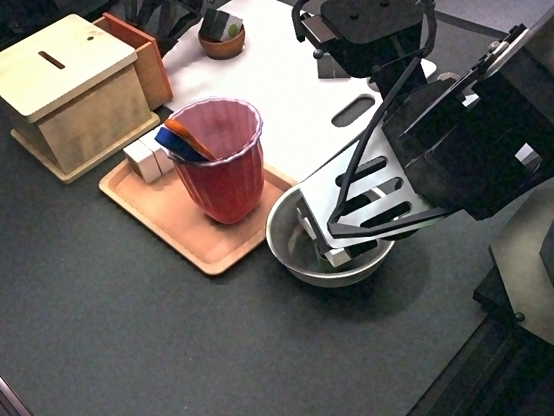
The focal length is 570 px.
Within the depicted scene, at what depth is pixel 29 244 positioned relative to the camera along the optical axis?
0.645 meters

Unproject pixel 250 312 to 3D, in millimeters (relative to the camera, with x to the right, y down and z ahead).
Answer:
(-25, 100, 549)

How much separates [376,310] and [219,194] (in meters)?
0.186

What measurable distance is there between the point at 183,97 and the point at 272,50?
149mm

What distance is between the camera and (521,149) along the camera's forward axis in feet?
1.148

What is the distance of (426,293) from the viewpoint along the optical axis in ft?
1.761

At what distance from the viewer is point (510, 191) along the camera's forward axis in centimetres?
26.1

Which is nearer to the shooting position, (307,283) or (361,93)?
(307,283)

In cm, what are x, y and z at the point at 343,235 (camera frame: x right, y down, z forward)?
(3.3, 1.3, 28.1)

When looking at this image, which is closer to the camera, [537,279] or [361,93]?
[537,279]

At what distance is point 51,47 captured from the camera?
0.705m

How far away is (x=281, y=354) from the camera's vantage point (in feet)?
1.692

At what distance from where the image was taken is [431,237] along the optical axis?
22.74 inches

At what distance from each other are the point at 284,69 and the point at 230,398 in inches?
18.15

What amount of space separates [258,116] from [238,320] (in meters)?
0.196

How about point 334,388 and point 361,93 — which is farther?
point 361,93

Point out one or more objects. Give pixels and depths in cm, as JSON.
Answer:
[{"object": "red cup", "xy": [239, 163], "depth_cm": 54.4}, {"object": "brown bowl", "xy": [236, 48], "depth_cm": 81.1}, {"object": "orange utensil", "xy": [200, 148], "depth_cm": 50.1}, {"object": "blue utensil", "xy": [170, 140], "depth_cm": 48.5}, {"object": "wooden box", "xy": [60, 94], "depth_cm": 63.5}]

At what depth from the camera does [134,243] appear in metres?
0.626
